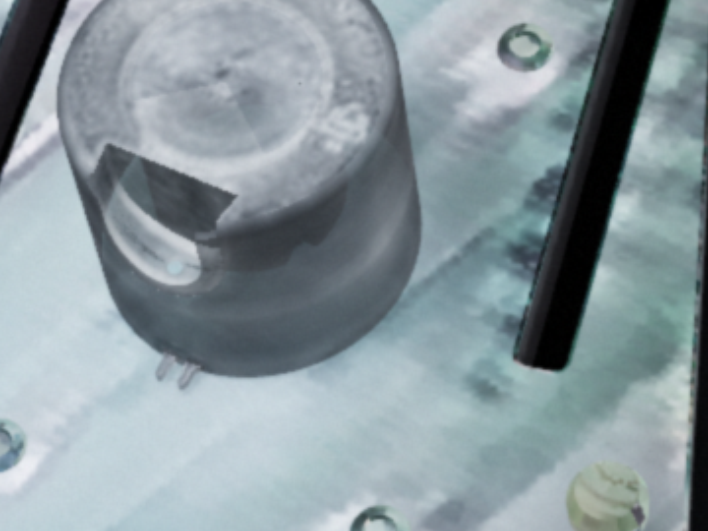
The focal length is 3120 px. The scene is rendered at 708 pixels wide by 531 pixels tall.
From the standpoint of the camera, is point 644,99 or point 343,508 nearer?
point 343,508

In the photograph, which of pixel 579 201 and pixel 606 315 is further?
pixel 579 201

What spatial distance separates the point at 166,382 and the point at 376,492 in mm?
44

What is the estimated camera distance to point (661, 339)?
21.71 inches

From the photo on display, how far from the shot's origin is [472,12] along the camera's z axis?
58.9 centimetres

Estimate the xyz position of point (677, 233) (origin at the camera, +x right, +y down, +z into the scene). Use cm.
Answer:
(5.8, -0.6, 56.2)

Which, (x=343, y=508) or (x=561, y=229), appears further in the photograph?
(x=561, y=229)

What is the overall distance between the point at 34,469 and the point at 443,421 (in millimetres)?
72

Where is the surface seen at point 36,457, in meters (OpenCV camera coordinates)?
(-0.056, 0.034, 0.551)

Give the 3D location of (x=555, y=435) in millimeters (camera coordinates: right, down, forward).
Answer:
(35, 30, 544)

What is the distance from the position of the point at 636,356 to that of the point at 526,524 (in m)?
0.038

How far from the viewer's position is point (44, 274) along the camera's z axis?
1.869ft

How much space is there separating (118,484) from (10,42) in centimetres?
10.1

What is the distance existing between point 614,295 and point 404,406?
0.043 m

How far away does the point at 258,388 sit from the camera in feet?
1.817

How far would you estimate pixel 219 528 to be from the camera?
541 millimetres

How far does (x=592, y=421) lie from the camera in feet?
1.787

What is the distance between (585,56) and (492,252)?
45 mm

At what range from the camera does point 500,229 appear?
0.566 m

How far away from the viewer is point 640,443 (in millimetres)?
542

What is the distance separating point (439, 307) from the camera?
1.833ft
